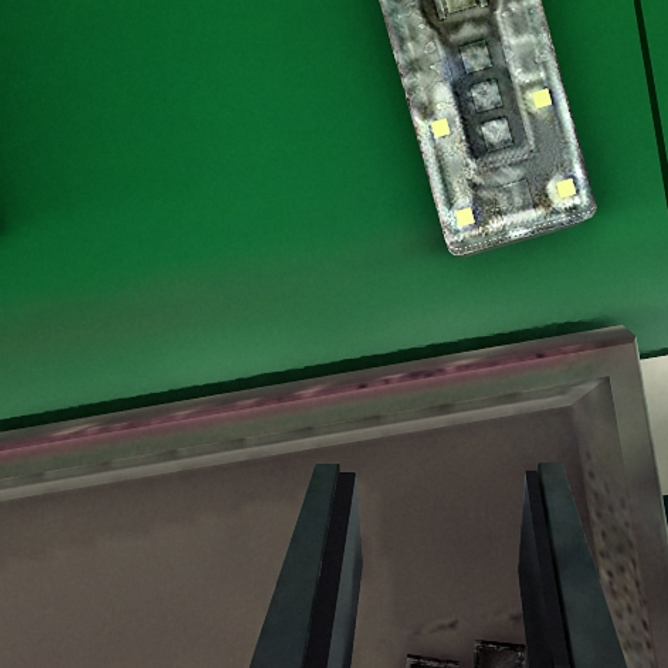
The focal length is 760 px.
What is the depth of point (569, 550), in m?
0.113
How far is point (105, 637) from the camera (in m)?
0.229
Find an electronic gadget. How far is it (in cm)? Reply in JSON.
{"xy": [507, 85], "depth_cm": 20.9}
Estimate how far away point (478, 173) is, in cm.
21.0
